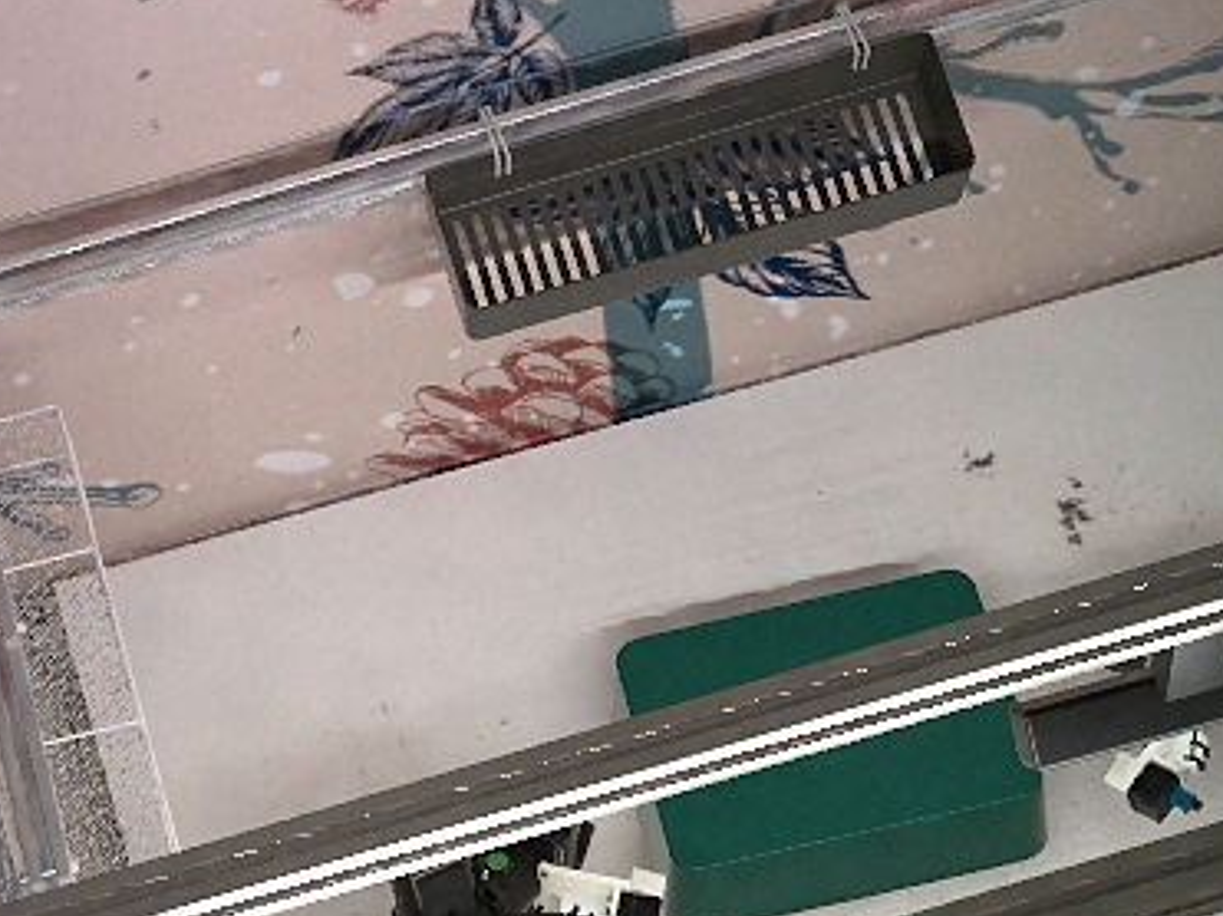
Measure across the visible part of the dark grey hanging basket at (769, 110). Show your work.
Physical size ~ 40.5 cm
Edge pixels: (435, 238), (950, 89)
Size in the image = sqrt((950 - 435)**2 + (238 - 89)**2) = 536 px
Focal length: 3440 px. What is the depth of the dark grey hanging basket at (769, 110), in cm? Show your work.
Distance from the camera = focal length * physical size / size in the image = 3440 * 40.5 / 536 = 259.9 cm
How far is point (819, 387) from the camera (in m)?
2.931
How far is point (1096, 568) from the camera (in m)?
2.801
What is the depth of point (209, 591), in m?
2.898
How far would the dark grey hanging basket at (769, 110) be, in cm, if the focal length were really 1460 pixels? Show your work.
Distance from the camera = focal length * physical size / size in the image = 1460 * 40.5 / 536 = 110.3 cm
